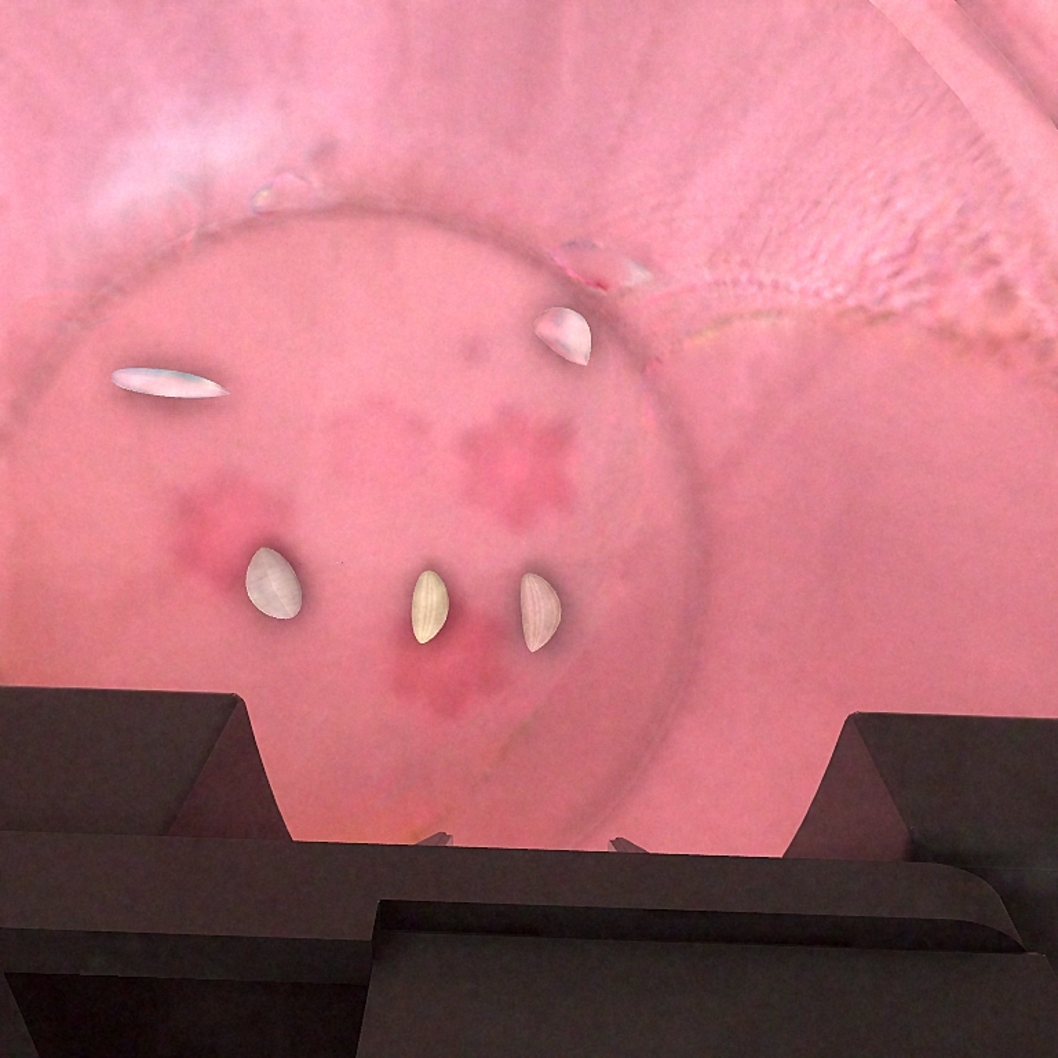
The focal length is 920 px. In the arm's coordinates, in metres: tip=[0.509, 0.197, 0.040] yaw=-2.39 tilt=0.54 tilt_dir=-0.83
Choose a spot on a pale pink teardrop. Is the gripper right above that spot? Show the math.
Pale pink teardrop: pixel (576, 339)
Spot straight below the gripper: (531, 711)
Error right in the picture ≈ 0.010 m
Error up in the picture ≈ 0.116 m
Picture right, in the arm's axes = (cos(yaw), sin(yaw)) = (cos(-2.39), sin(-2.39)) = (-0.731, -0.683)
Picture up, in the arm's axes = (-sin(yaw), cos(yaw)) = (0.683, -0.731)
Move = error right × picture right + error up × picture up = 0.010 × (-0.731, -0.683) + 0.116 × (0.683, -0.731) = (0.072, -0.092) m
Goal = tip + move = (0.509, 0.197) + (0.072, -0.092) = (0.581, 0.105) m
Length of the move = √(0.072² + (-0.092)²) = 0.117 m
Lined up (within 0.02 m)? 0.117 ≥ 0.02, so no
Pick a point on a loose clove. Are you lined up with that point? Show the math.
Loose clove: pixel (274, 598)
Spot straight below the gripper: (531, 711)
Error right in the picture ≈ -0.080 m
Error up in the picture ≈ 0.033 m
Picture right, in the arm's axes = (cos(yaw), sin(yaw)) = (cos(-2.39), sin(-2.39)) = (-0.731, -0.683)
Picture up, in the arm's axes = (-sin(yaw), cos(yaw)) = (0.683, -0.731)
Move = error right × picture right + error up × picture up = -0.080 × (-0.731, -0.683) + 0.033 × (0.683, -0.731) = (0.081, 0.031) m
Goal = tip + move = (0.509, 0.197) + (0.081, 0.031) = (0.590, 0.228) m
Length of the move = √(0.081² + 0.031²) = 0.087 m
Lined up (within 0.02 m)? 0.087 ≥ 0.02, so no
